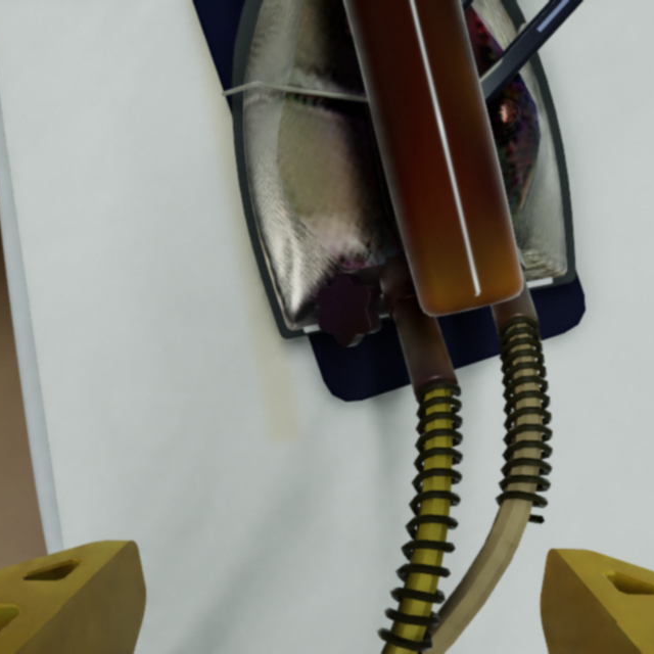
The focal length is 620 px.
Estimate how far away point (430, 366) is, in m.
0.181
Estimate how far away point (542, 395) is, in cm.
17.6
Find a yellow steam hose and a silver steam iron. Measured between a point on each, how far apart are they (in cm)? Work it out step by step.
Yellow steam hose: at (428, 517), depth: about 15.4 cm
Silver steam iron: at (374, 123), depth: about 17.0 cm
Difference across the image: about 10.4 cm
Depth difference = 17.0 - 15.4 = 1.6 cm
Straight-line distance = sqrt(difference across the image^2 + depth difference^2) = sqrt(10.4^2 + 1.6^2) = 10.5 cm
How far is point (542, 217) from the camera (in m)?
0.227
